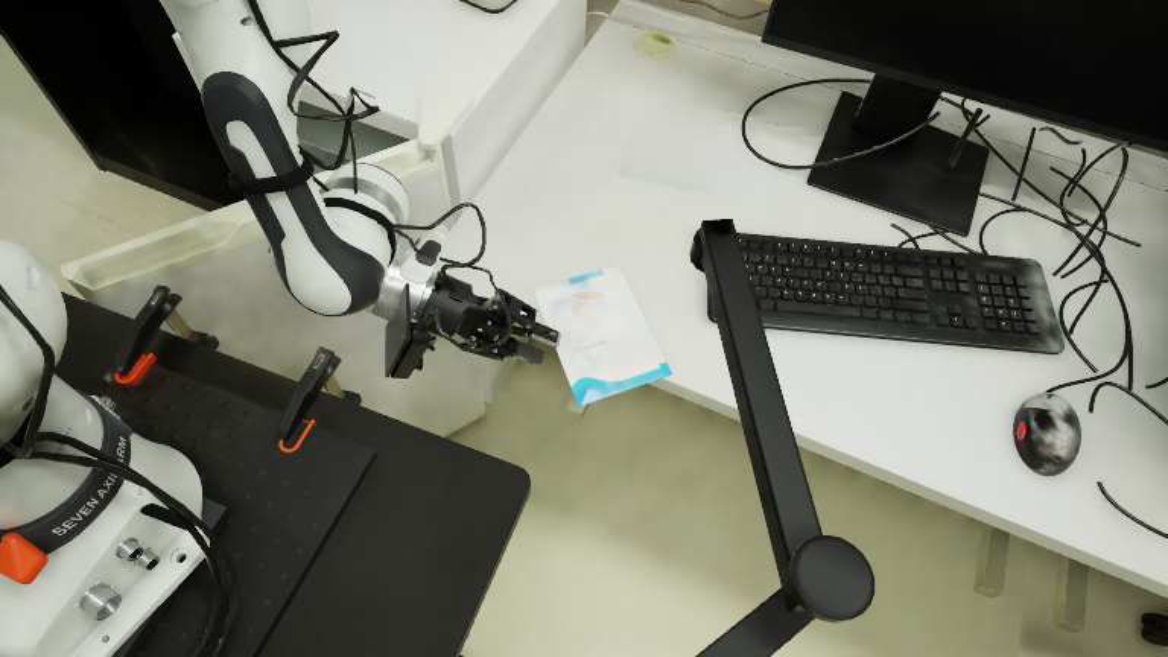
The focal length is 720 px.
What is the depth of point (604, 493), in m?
1.601
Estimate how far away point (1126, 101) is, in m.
0.928
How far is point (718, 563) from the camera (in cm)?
152.7
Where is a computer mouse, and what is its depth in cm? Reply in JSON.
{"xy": [1054, 441], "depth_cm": 86.5}
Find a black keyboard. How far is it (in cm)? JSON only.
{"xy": [1021, 309], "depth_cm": 99.9}
